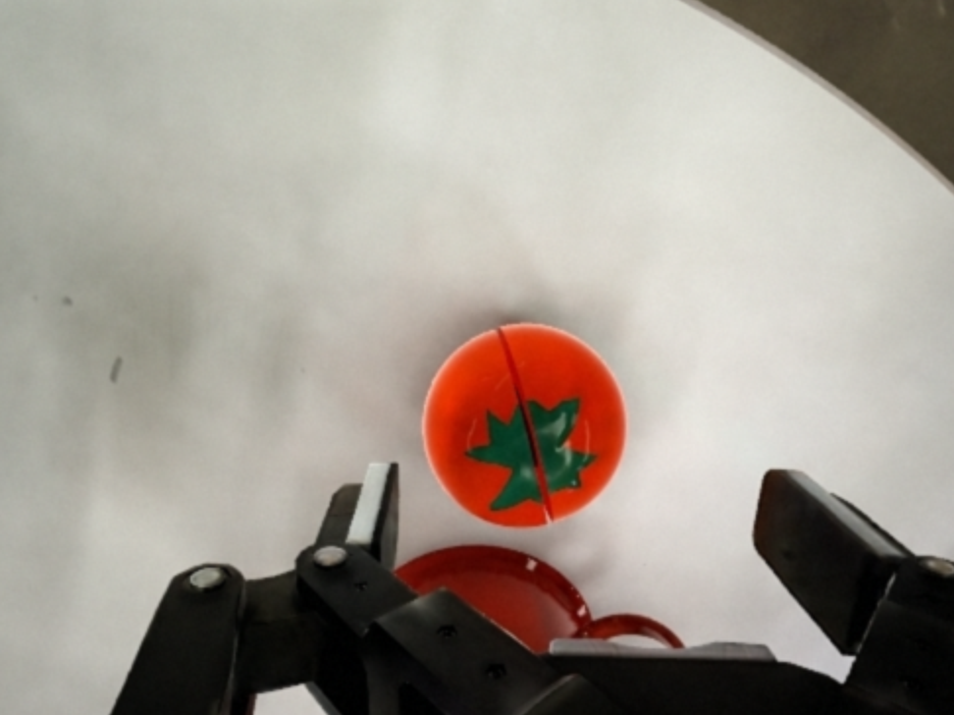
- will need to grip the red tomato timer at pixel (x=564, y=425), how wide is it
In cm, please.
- Roughly 6 centimeters
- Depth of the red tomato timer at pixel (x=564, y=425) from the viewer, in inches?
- Roughly 7 inches
